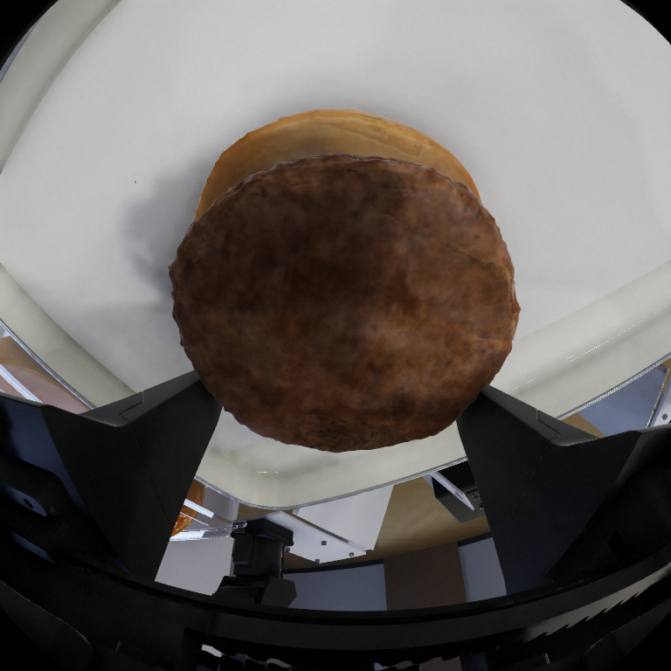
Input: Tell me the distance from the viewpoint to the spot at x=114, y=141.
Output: Roughly 84mm.
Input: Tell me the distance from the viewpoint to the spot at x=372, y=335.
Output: Roughly 78mm.
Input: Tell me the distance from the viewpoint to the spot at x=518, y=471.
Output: Roughly 68mm.
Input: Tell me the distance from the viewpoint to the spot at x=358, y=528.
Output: Roughly 485mm.
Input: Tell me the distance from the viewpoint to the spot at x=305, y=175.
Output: Roughly 61mm.
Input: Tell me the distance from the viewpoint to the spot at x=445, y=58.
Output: Roughly 72mm.
